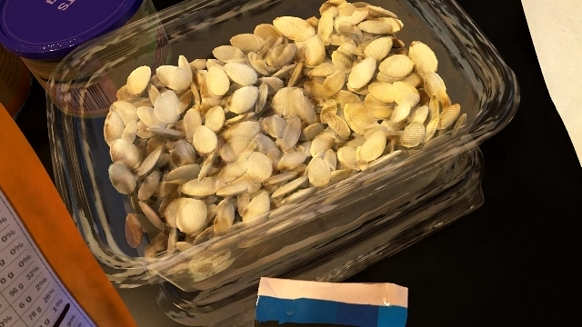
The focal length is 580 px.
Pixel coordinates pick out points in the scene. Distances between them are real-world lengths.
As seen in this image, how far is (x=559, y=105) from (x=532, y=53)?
41mm

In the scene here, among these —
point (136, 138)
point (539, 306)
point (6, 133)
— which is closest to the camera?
point (6, 133)

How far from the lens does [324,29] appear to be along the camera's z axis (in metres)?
0.293

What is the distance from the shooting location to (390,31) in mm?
277

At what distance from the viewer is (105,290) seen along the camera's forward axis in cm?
20.8

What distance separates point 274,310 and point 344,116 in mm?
122

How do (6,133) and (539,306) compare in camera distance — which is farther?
(539,306)

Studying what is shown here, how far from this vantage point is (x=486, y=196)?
0.907 ft

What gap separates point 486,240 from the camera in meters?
0.264

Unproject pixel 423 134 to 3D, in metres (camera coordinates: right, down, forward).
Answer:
(0.055, -0.012, 0.242)

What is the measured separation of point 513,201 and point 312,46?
0.121 metres

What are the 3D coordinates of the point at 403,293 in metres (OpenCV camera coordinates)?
(0.033, 0.038, 0.172)

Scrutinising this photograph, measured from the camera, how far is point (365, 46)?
0.278 meters

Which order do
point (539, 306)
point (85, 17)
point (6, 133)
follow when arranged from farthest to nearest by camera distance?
point (85, 17) > point (539, 306) > point (6, 133)

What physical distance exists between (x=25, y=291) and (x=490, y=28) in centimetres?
27.8

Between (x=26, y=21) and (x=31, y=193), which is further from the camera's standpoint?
(x=26, y=21)

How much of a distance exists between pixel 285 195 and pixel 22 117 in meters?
0.197

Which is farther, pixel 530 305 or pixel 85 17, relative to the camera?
pixel 85 17

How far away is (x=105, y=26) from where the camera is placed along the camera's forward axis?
29.9 centimetres

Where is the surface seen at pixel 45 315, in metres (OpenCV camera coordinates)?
(-0.077, 0.048, 0.182)

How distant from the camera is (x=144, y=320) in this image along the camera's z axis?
0.272m

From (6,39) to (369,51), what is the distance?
0.190 meters

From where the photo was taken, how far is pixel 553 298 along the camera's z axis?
0.802 feet
